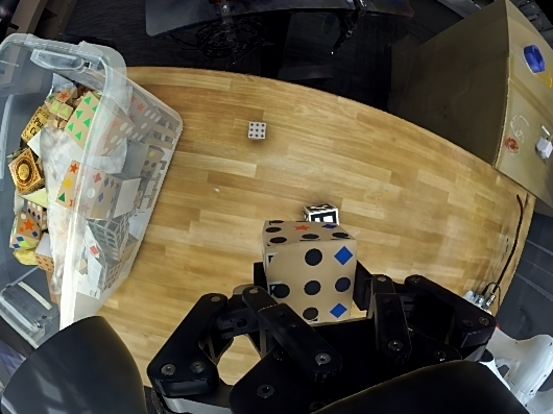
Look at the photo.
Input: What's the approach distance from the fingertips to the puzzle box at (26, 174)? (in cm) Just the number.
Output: 12.2
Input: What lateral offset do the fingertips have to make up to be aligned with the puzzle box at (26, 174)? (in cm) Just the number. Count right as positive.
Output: -40.9
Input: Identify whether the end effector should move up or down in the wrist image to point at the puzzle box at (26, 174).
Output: up
